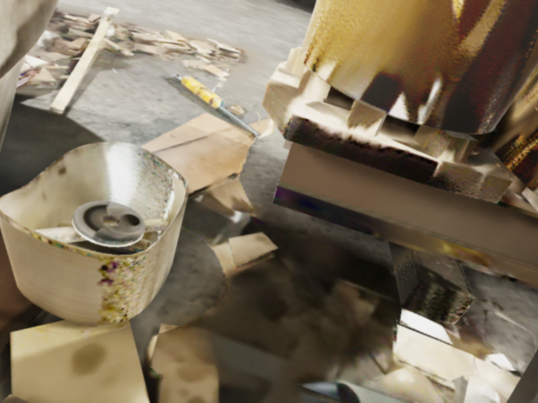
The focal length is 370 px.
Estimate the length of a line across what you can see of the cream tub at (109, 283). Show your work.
True size ≈ 12.9 cm
Edge pixels: (54, 162), (149, 303)
Apparent size = √((149 − 54)² + (303 − 162)²) = 170 px
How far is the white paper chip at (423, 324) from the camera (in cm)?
33.4
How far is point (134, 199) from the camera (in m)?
0.34
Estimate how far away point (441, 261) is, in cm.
39.2
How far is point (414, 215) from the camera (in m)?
0.40
